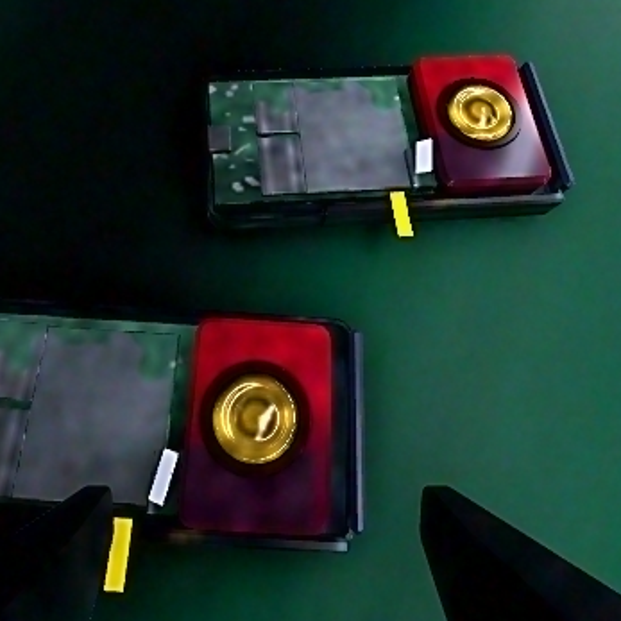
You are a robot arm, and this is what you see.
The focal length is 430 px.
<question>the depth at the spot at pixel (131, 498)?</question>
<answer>3.9 inches</answer>
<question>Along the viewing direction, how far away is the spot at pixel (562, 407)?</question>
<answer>5.3 inches</answer>
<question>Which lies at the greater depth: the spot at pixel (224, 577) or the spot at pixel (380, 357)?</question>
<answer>the spot at pixel (380, 357)</answer>
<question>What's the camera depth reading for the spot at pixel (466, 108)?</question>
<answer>5.3 inches</answer>
